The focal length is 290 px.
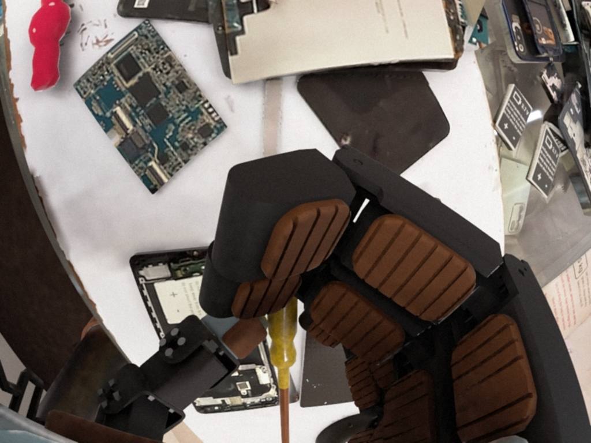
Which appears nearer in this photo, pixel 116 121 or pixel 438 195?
pixel 116 121

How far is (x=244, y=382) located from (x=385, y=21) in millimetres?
262

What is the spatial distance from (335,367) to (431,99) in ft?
0.686

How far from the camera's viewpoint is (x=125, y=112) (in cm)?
14.3

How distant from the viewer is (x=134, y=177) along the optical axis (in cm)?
15.6

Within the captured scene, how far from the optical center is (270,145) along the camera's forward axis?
16.1 cm

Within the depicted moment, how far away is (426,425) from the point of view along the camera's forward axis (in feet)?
0.154

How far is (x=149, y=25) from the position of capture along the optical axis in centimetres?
13.0

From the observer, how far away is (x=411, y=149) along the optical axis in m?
0.173

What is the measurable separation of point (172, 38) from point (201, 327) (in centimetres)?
15.7

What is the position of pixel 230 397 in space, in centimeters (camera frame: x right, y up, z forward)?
(-5.3, -14.4, 20.5)

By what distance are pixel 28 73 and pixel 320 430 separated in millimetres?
392

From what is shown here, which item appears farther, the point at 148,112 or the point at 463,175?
the point at 463,175

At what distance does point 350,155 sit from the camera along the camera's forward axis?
0.064 metres

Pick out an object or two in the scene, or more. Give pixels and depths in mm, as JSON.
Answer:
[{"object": "pink handled toothbrush", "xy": [43, 63], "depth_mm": 110}, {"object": "blue-green circuit board", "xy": [119, 83], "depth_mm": 137}, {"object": "yellow handled screwdriver", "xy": [281, 337], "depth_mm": 133}, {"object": "battery", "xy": [513, 111], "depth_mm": 187}]

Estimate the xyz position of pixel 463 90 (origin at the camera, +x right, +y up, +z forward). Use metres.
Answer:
(0.120, 0.094, 0.171)

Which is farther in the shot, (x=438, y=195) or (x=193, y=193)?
(x=438, y=195)

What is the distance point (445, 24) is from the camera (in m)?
0.131
